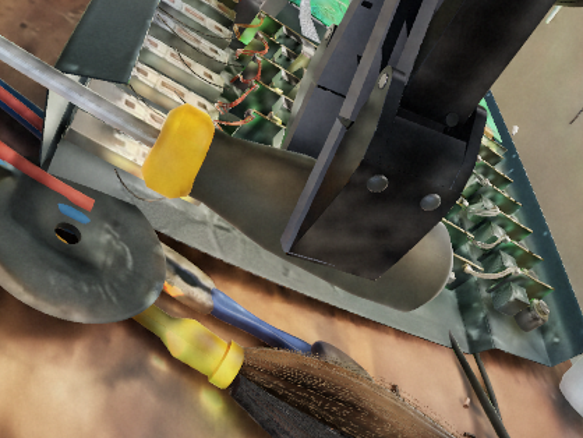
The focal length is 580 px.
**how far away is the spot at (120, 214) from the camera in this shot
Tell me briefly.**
0.296 m from the camera.

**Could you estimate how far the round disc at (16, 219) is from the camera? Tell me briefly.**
Depth: 0.246 m.

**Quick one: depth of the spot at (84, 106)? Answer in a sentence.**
I'd estimate 0.142 m.

